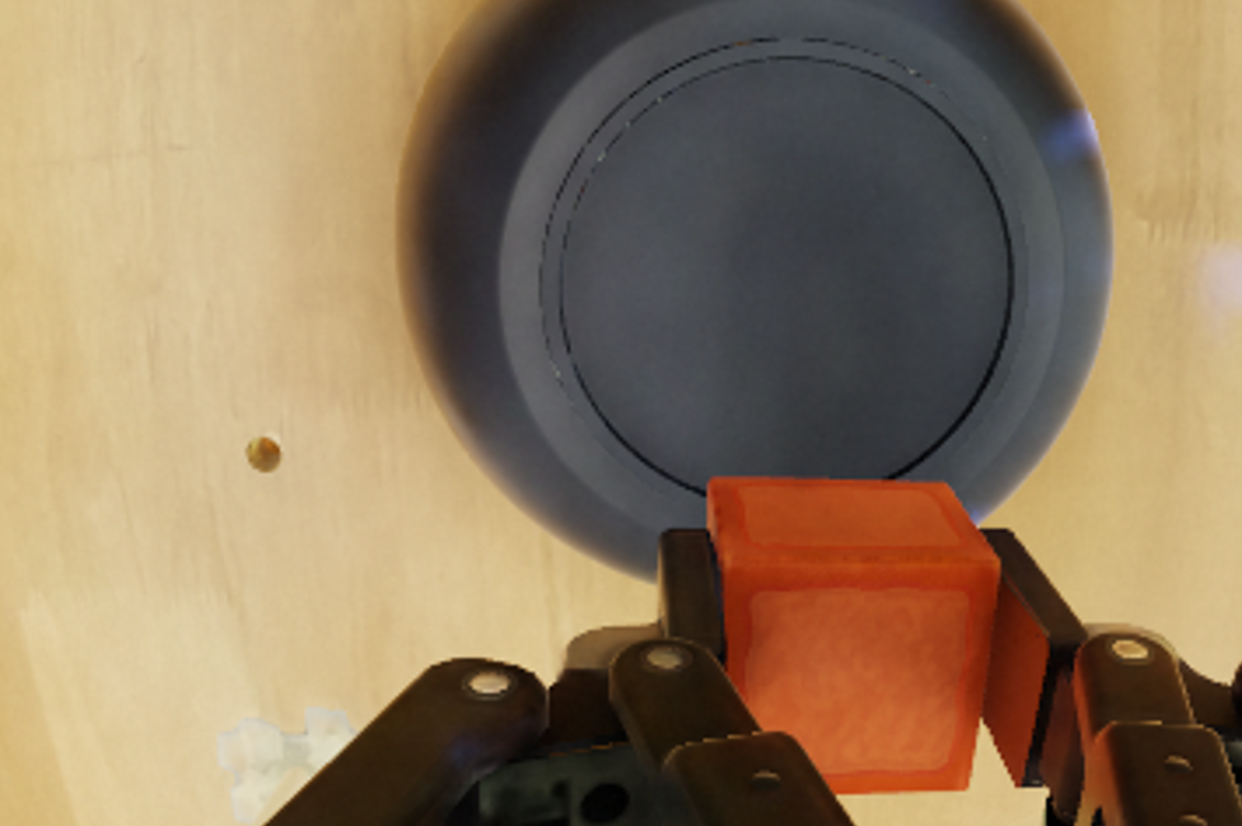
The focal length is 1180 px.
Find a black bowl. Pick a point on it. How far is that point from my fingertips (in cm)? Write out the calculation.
Where the fingertips would meet: pixel (833, 584), depth ~ 17.1 cm
Black bowl: pixel (743, 295), depth ~ 21.3 cm
Forward = object depth - fingertip depth = 21.3 - 17.1 = 4.2 cm
Right of the fingertips ~ -0.8 cm
Down from the fingertips ~ -4.9 cm
Total distance = sqrt(forward**2 + right**2 + down**2) = sqrt(4.2**2 + (-0.8)**2 + (-4.9)**2) = 6.5 cm
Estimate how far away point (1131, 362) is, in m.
0.28
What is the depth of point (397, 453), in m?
0.29
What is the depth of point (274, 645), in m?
0.31
